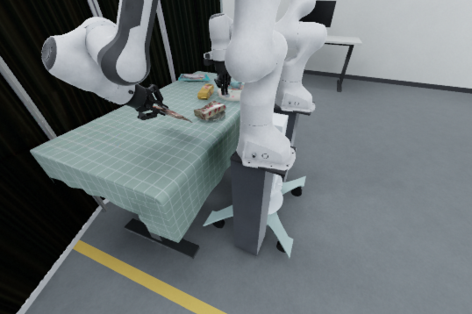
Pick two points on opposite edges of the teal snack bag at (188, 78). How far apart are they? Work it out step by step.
True size ≈ 20.7 cm
Edges: (178, 78), (208, 78)
Size in pixels = 208 − 178 = 30 px
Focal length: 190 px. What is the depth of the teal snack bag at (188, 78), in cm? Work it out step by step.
Depth = focal length × true size ÷ size in pixels = 190 × 20.7 ÷ 30 = 131.1 cm
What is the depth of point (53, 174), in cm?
74.8
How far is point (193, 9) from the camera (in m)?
1.48
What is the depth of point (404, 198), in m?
1.44
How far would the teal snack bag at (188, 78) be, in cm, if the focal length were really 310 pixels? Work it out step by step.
Depth = focal length × true size ÷ size in pixels = 310 × 20.7 ÷ 30 = 213.9 cm
